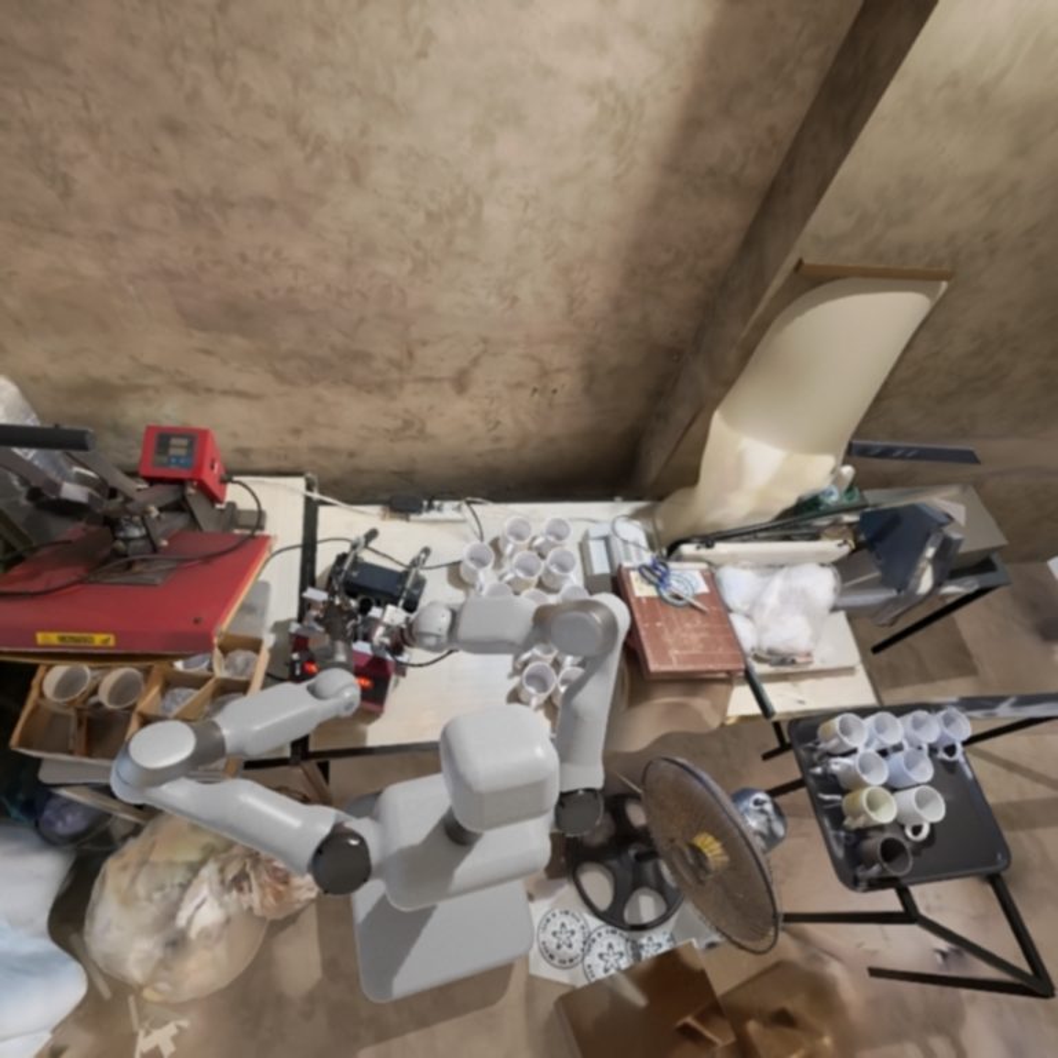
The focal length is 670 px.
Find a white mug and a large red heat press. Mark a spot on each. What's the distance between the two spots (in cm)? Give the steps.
White mug: pixel (536, 690), depth ≈ 174.0 cm
Large red heat press: pixel (186, 588), depth ≈ 125.2 cm
Gap in the image plane ≈ 72.5 cm
Depth gap = 174.0 - 125.2 = 48.8 cm
Straight-line distance = √(gap in the image plane² + depth gap²) = √(72.5² + 48.8²) = 87.4 cm
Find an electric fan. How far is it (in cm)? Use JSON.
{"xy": [718, 845], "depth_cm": 134.6}
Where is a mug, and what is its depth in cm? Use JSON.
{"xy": [874, 863], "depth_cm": 160.5}
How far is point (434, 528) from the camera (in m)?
1.93
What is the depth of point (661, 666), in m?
1.60
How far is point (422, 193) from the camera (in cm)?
128.0
